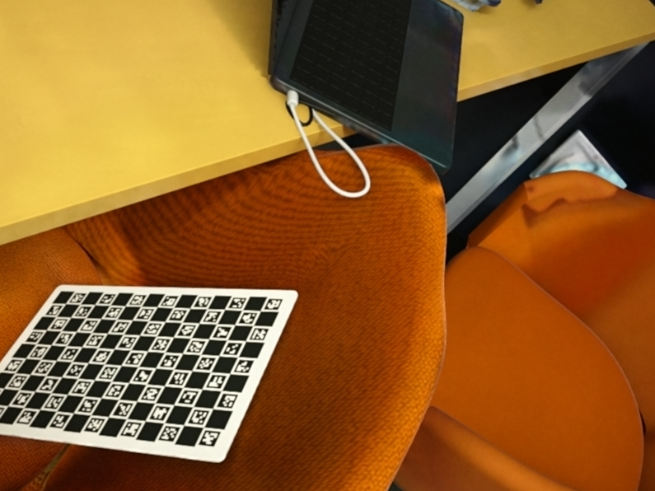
At what distance from the camera does the laptop @ (x=343, y=25) appear? Write numbers in words.
Eight hundred seventy-two millimetres
Would you say the spot at (x=605, y=417) or the spot at (x=329, y=100) is farther from the camera?
The spot at (x=605, y=417)
Is the spot at (x=56, y=346) nearer to the point the photo was taken from than the checkered calibration board @ (x=195, y=403)?
No
How far does the spot at (x=353, y=28) lie from the point of view of this shot? Write numbers in words.
Eight hundred seventy-seven millimetres
